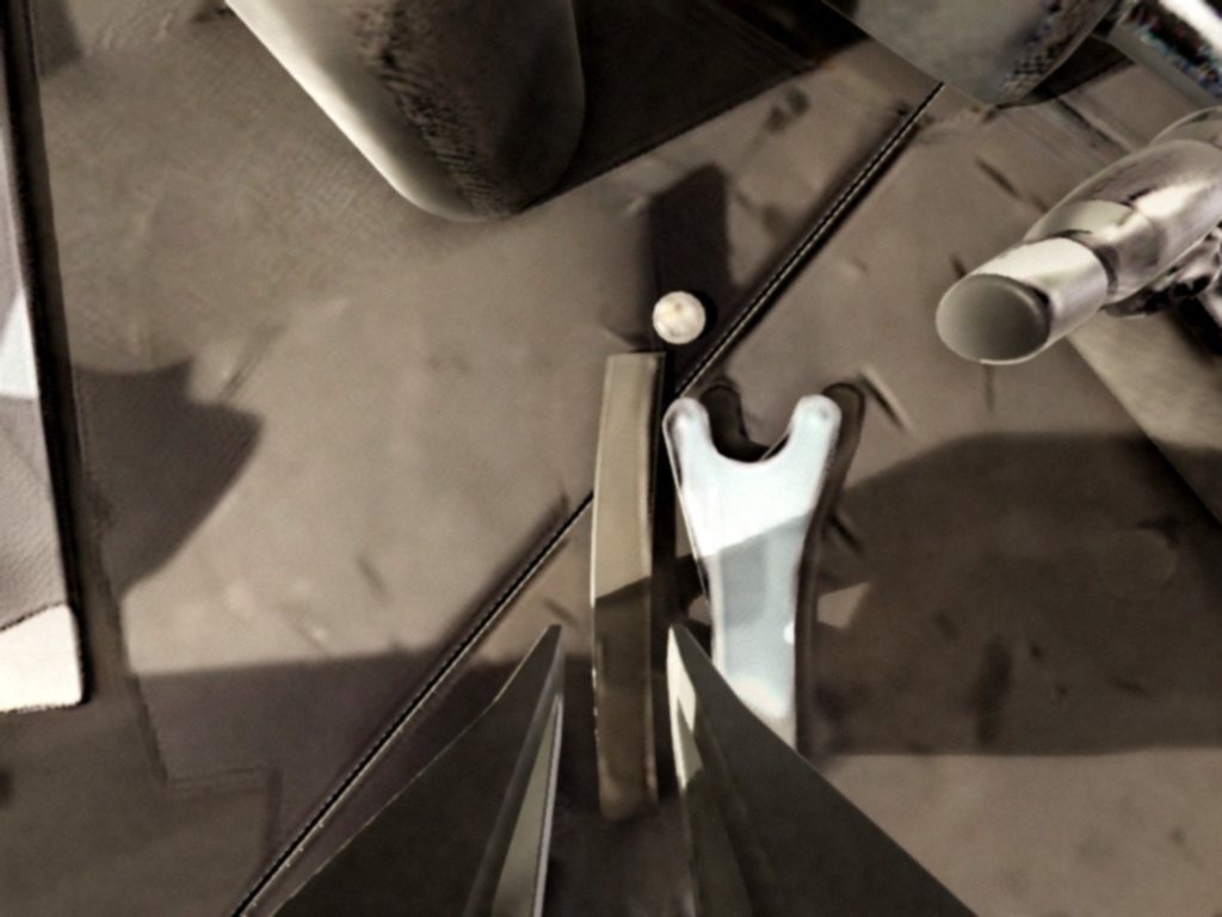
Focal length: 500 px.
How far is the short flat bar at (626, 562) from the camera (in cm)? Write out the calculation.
Physical size ≈ 11.6 cm
Edge pixels: (623, 820), (630, 353)
Size in pixels = √((630 − 623)² + (820 − 353)²) = 467 px
Depth = focal length × physical size ÷ size in pixels = 500 × 11.6 ÷ 467 = 12.4 cm
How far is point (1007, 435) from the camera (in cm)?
12.8
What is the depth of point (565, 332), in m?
0.13
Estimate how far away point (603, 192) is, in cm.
13.1
